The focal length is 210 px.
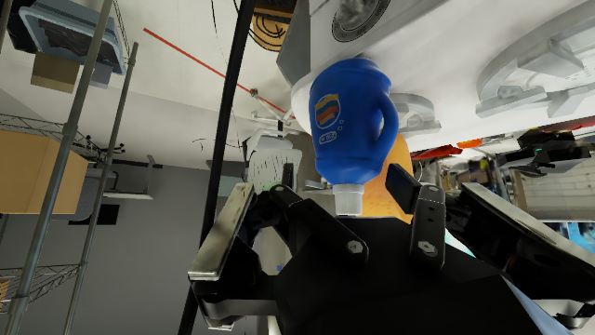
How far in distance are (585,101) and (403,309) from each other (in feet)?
1.22

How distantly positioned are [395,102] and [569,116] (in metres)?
0.25

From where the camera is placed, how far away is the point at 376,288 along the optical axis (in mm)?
67

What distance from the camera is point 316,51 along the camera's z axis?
217 mm

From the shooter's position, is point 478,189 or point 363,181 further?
point 363,181

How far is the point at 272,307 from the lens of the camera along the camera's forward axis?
0.07m

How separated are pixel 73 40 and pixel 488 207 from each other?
1.49 m

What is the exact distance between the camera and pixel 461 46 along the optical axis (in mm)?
162

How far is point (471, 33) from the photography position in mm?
151

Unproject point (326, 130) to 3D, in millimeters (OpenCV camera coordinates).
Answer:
(24, -30, 169)

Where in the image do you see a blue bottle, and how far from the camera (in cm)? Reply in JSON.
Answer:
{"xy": [343, 116], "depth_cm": 16.0}

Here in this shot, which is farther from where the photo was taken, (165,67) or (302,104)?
(165,67)

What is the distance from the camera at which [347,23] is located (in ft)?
0.60

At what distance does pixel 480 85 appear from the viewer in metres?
0.19

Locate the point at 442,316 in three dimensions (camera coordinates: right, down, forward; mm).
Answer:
(27, 28, 40)

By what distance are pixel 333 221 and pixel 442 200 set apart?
0.06m

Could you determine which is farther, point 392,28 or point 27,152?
point 27,152

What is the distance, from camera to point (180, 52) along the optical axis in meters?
1.37
